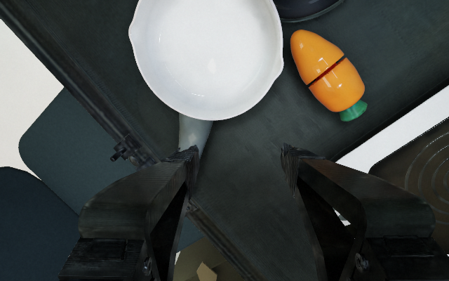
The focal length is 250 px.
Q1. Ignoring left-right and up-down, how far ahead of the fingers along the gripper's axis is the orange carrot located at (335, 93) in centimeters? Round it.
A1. 6 cm.

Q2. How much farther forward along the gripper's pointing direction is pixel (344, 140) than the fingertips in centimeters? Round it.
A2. 8 cm ahead.

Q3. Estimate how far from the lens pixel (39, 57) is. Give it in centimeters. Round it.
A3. Looks like 25 cm.

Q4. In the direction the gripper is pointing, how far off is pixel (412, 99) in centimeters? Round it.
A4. Approx. 8 cm.

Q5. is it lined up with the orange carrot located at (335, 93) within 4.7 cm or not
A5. Nope

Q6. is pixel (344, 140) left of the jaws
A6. Nope

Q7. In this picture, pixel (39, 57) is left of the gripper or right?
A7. Left, as far as I can tell.

